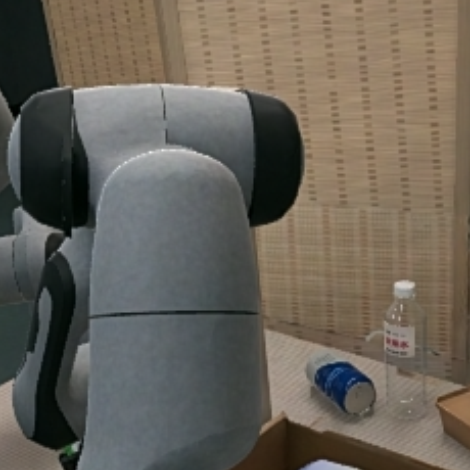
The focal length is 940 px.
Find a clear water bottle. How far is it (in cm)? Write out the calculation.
Location: (399, 403)
Endpoints: (384, 357), (427, 357)
Size in pixels = 427 - 384 = 43 px
Real size ~ 6.1 cm
Distance from the camera = focal length * real size / size in pixels = 940 * 6.1 / 43 = 133.3 cm
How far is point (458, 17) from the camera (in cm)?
158.5
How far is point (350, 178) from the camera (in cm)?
175.1
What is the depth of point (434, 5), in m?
1.591
